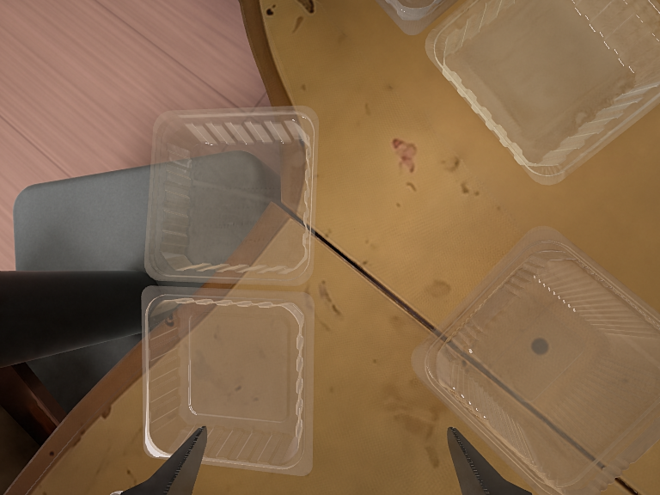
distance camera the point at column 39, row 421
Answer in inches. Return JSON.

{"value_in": 26.1}

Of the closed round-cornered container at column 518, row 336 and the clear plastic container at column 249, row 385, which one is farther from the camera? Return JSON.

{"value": "clear plastic container"}

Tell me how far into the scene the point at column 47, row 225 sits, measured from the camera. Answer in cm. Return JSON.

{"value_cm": 84.7}

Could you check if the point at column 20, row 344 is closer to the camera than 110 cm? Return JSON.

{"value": true}

